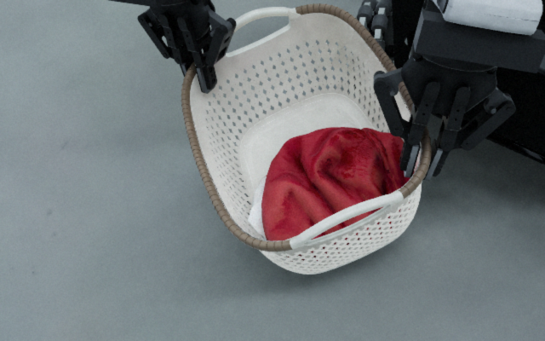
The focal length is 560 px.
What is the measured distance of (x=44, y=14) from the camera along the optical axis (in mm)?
1185

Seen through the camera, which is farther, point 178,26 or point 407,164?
point 178,26

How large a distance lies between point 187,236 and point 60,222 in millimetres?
226

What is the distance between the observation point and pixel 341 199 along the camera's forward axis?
616mm

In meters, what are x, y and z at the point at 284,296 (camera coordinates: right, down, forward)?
(0.016, 0.164, 0.730)

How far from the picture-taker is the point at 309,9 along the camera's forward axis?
0.674m

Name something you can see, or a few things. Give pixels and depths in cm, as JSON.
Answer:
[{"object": "laundry basket", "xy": [195, 106], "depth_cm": 66.9}]

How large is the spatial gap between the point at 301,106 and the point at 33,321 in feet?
1.623

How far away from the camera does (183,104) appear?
0.648m

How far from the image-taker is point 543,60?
617 mm

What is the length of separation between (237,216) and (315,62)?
251 mm

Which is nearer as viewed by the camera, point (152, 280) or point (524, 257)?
point (524, 257)

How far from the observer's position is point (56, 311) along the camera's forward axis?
0.803 m

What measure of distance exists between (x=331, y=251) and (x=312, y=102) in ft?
0.893

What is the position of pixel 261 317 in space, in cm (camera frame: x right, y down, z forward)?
(-1.5, 19.0, 72.3)

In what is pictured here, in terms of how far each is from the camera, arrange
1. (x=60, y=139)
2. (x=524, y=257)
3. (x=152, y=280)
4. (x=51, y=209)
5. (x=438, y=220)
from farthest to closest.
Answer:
(x=60, y=139), (x=51, y=209), (x=152, y=280), (x=438, y=220), (x=524, y=257)

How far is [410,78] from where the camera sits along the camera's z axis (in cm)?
49.7

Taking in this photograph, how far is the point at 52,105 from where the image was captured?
103.1 centimetres
